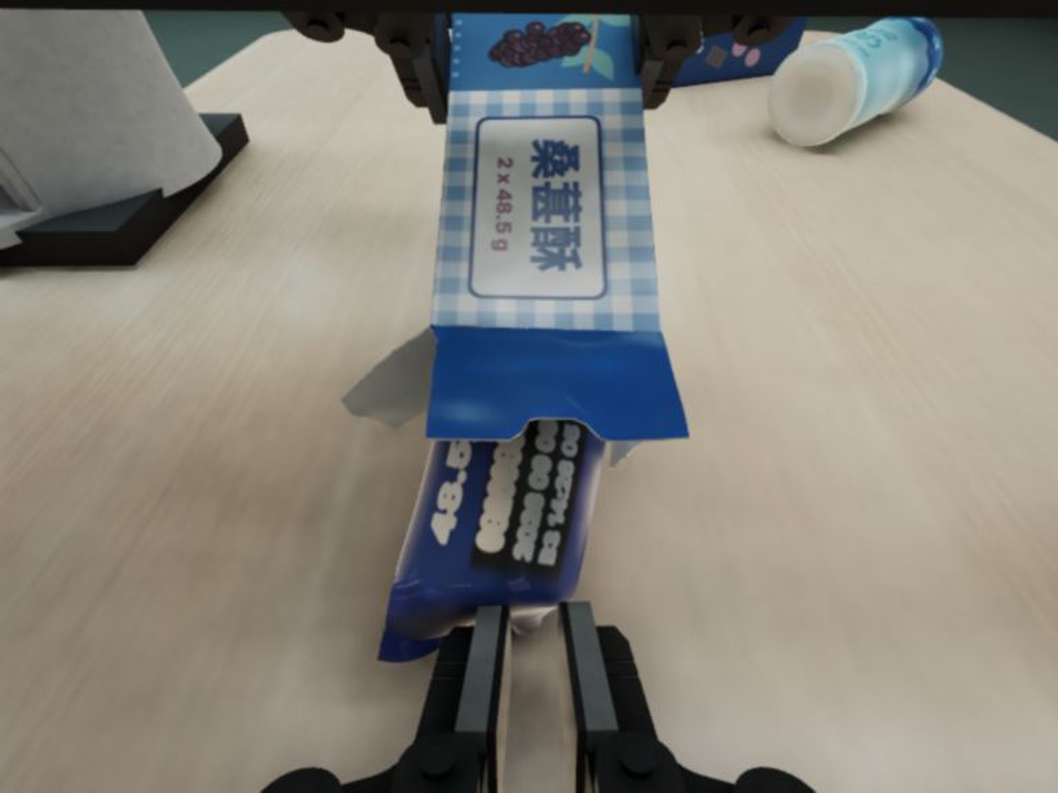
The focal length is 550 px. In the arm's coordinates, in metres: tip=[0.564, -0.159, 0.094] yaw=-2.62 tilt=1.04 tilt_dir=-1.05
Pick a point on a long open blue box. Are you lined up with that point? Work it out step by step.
Long open blue box: pixel (537, 263)
Going straight down, the gripper lands at: (533, 697)
Error right in the image ≈ 0.000 m
Error up in the image ≈ 0.072 m
Image right, in the arm's axes = (cos(yaw), sin(yaw)) = (cos(-2.62), sin(-2.62)) = (-0.867, -0.498)
Image up, in the arm's axes = (-sin(yaw), cos(yaw)) = (0.498, -0.867)
Move = error right · image right + error up · image up = 0.000 · (-0.867, -0.498) + 0.072 · (0.498, -0.867) = (0.036, -0.062) m
Target = tip + move = (0.564, -0.159) + (0.036, -0.062) = (0.600, -0.221) m
Distance to move = √(0.036² + (-0.062)²) = 0.072 m
Lined up (within 0.02 m)? 0.072 ≥ 0.02, so no
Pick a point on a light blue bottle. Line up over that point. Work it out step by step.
Light blue bottle: pixel (832, 101)
Going straight down, the gripper lands at: (533, 697)
Error right in the image ≈ 0.201 m
Error up in the image ≈ 0.357 m
Image right, in the arm's axes = (cos(yaw), sin(yaw)) = (cos(-2.62), sin(-2.62)) = (-0.867, -0.498)
Image up, in the arm's axes = (-sin(yaw), cos(yaw)) = (0.498, -0.867)
Move = error right · image right + error up · image up = 0.201 · (-0.867, -0.498) + 0.357 · (0.498, -0.867) = (0.004, -0.410) m
Target = tip + move = (0.564, -0.159) + (0.004, -0.410) = (0.568, -0.569) m
Distance to move = √(0.004² + (-0.410)²) = 0.410 m
Lined up already (within 0.02 m)? 0.410 ≥ 0.02, so no
